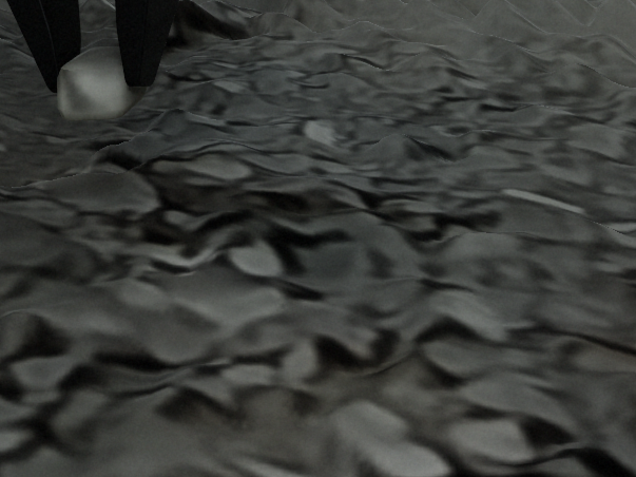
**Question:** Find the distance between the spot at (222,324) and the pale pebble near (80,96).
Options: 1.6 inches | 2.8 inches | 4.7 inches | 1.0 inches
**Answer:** 2.8 inches

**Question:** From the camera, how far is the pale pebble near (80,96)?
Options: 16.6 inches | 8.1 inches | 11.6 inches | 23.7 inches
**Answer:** 11.6 inches

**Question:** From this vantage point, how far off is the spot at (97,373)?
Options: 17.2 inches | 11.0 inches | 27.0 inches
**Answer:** 11.0 inches

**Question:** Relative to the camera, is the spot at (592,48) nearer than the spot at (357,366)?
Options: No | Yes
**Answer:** No

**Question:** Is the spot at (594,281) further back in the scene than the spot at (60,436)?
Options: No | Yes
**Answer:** Yes

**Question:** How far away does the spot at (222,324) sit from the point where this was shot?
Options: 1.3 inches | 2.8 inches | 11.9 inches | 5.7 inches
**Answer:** 11.9 inches

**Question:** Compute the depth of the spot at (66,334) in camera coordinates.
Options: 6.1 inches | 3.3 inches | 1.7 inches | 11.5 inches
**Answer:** 11.5 inches

